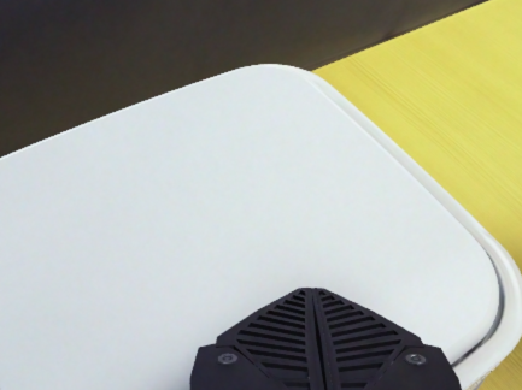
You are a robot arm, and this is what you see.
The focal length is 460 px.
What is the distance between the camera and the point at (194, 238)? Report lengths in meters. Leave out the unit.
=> 0.20
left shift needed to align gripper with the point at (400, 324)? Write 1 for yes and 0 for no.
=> 0
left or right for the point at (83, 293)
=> left
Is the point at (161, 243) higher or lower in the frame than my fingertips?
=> higher
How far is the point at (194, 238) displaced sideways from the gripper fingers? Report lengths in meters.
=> left: 0.05
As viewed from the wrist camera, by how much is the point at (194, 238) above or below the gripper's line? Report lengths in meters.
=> up: 0.02
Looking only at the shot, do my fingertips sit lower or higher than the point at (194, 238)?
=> lower
